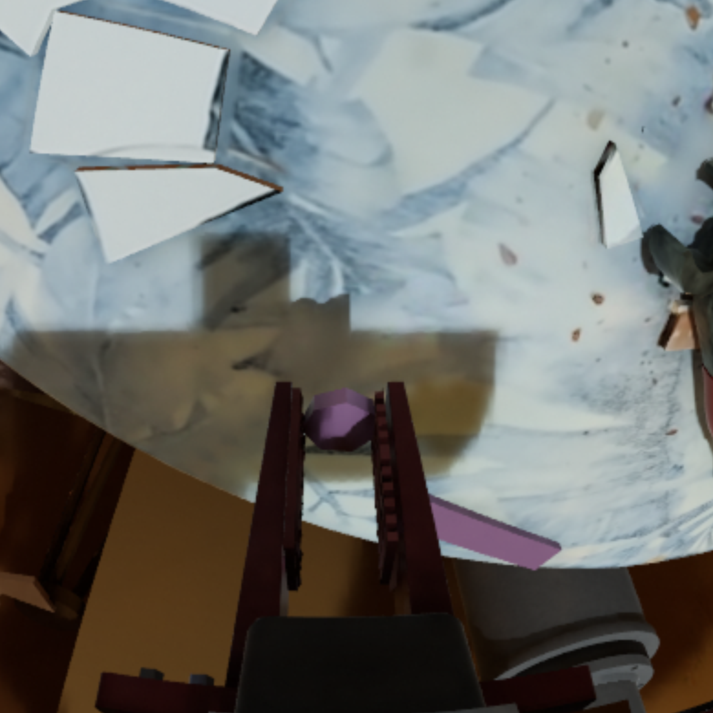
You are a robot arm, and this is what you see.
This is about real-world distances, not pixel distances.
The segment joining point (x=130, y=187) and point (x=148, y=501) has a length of 75.0 cm.
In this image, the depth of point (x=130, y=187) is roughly 16.0 cm.
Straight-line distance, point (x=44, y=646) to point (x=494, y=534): 83.3 cm.
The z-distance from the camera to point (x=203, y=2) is 13.0 cm.
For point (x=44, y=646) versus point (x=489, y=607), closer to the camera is point (x=489, y=607).
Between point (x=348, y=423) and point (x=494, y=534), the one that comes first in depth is point (x=348, y=423).
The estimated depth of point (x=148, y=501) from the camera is 81.8 cm.
